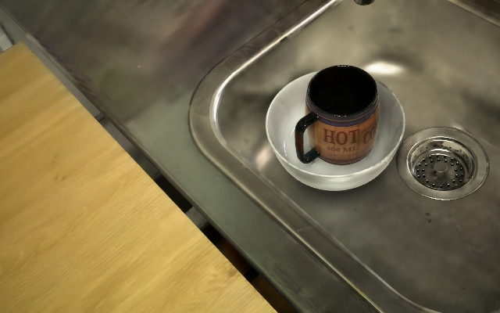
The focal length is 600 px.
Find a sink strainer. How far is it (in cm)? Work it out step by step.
Pixel: (453, 158)
Edges: (409, 165), (474, 165)
Size in the image = 474 - 409 = 65 px
Actual size ≈ 8.2 cm
Distance from the camera = focal length * actual size / size in the image = 600 * 8.2 / 65 = 75.7 cm
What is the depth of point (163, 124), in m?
0.714
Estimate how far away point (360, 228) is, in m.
0.753
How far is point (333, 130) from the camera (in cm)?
74.0
